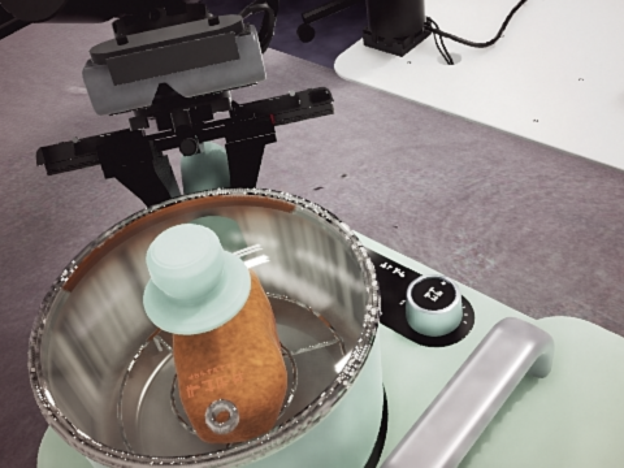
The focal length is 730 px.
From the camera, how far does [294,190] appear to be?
62.8 cm

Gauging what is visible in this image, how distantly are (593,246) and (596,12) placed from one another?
0.354 metres

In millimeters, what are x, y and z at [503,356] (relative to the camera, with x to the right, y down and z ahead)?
(86, 55, 325)

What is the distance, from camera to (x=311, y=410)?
0.288 meters

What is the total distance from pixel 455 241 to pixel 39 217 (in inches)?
14.29

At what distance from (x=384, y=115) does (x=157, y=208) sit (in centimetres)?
35.6

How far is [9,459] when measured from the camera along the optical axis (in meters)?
0.471

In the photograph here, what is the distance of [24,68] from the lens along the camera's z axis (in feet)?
2.797

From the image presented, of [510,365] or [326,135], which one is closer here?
[510,365]

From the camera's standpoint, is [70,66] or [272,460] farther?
[70,66]

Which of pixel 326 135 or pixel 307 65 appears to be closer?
pixel 326 135

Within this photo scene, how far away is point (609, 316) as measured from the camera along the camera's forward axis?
0.488 meters

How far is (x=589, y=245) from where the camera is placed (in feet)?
1.764

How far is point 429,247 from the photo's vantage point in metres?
0.557

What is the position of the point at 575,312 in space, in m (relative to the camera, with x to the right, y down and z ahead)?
(0.181, 0.054, 0.495)

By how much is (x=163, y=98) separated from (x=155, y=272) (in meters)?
0.107

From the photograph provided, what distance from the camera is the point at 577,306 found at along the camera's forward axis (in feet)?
1.635

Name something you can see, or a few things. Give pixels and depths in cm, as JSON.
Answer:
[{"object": "clear lid", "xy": [219, 297], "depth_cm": 31.6}]
